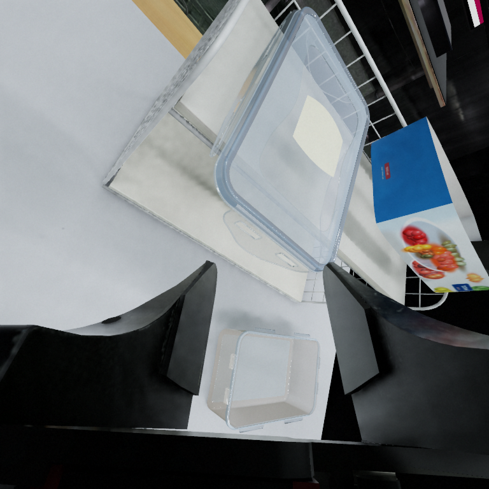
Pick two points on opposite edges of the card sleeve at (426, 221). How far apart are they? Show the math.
Actual size ≈ 18.3 cm
Opposite edges: (386, 136), (459, 291)
Apparent size = sqrt((459 - 386)^2 + (291 - 136)^2) = 171 px
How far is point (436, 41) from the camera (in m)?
1.08
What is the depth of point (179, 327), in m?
0.09
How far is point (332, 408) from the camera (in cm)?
131.1
